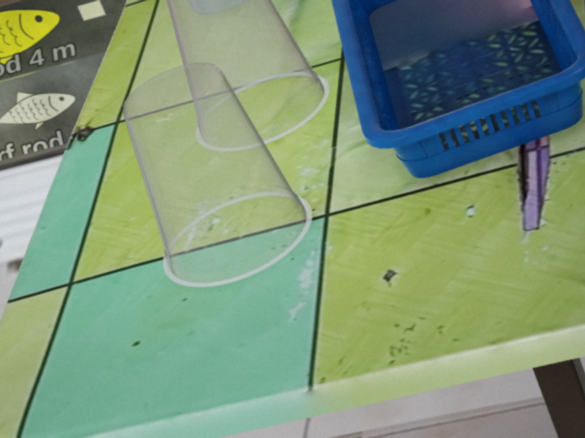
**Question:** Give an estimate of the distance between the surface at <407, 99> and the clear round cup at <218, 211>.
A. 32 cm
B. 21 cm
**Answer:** B

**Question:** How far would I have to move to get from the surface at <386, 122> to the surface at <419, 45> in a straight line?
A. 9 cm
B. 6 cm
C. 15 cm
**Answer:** C

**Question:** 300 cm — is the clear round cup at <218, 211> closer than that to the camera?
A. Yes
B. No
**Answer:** A

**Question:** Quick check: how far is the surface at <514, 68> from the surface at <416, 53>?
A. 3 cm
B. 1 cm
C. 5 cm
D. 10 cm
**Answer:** D

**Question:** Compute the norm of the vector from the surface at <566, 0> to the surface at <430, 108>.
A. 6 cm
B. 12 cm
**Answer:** B

